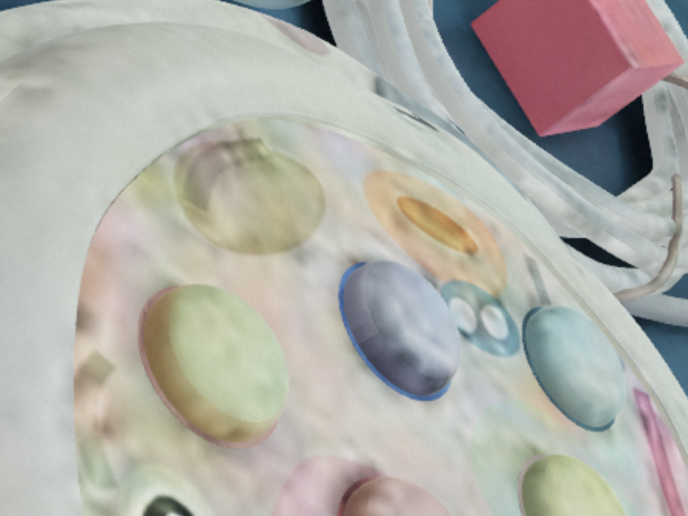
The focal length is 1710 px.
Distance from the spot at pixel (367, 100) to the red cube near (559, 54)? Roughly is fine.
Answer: 15 cm.
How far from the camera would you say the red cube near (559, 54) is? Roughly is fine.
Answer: 44 cm.
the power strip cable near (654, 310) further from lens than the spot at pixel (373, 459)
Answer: Yes.
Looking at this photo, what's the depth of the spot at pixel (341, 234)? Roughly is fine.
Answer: 27 cm.
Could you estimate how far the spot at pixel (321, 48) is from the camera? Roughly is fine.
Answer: 33 cm.
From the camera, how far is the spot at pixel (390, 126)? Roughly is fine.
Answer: 30 cm.
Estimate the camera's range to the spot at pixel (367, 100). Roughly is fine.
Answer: 30 cm.
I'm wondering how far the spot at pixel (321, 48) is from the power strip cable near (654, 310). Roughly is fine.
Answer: 13 cm.
